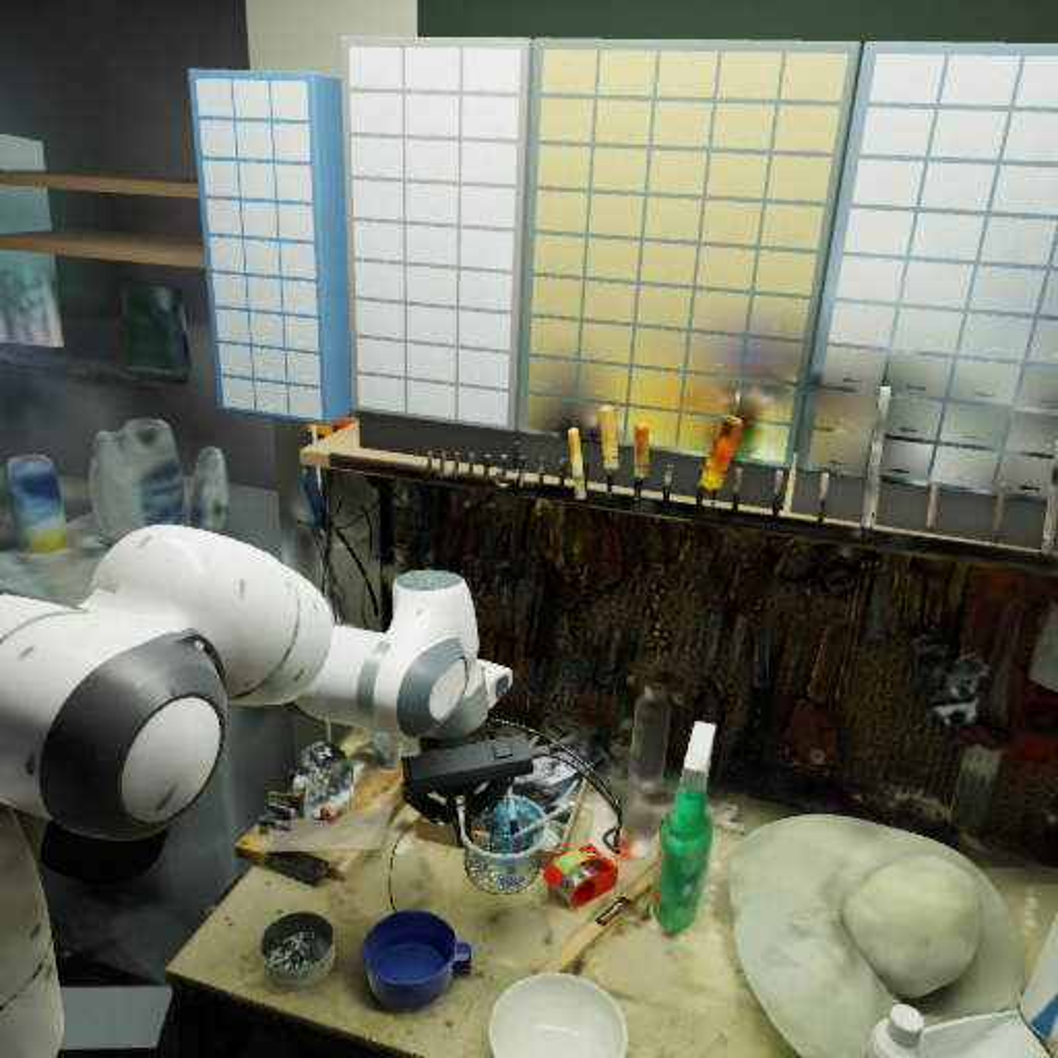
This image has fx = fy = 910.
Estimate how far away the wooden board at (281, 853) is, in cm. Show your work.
True size ≈ 16.3 cm
Edges: (237, 843), (352, 871)
Apparent size = √((352 − 237)² + (871 − 843)²) = 118 px
Depth = focal length × true size ÷ apparent size = 910 × 16.3 ÷ 118 = 125.7 cm
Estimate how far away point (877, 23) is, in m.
1.056
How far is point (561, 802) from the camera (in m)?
1.287
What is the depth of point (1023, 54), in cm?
80.9
